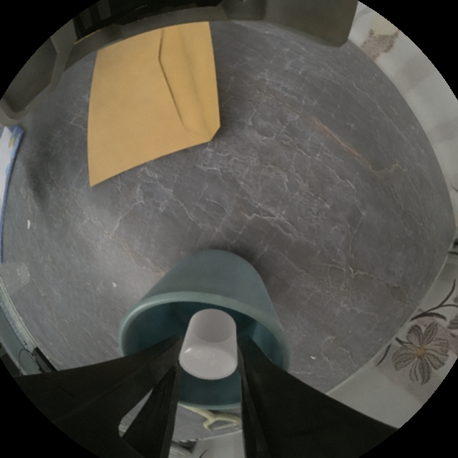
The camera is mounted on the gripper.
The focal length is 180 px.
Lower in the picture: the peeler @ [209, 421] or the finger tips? the peeler @ [209, 421]
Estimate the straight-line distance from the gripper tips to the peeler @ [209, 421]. approx 20.9 centimetres
